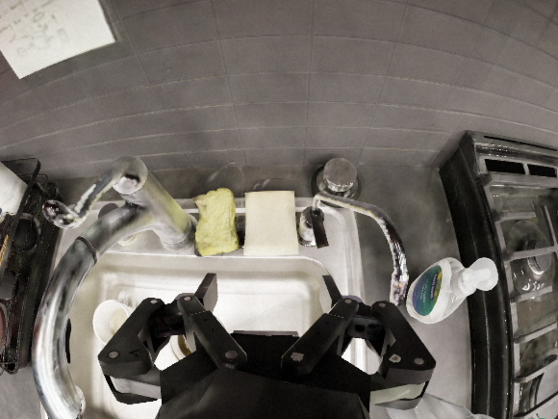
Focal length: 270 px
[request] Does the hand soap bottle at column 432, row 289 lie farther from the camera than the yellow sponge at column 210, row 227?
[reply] Nope.
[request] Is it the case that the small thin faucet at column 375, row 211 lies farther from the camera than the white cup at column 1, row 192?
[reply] Nope.
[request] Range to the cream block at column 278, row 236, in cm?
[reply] 37.3
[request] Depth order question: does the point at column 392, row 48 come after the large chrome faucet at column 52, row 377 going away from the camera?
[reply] Yep.
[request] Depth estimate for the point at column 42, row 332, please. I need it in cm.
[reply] 15.2
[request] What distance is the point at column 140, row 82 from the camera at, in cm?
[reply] 28.5
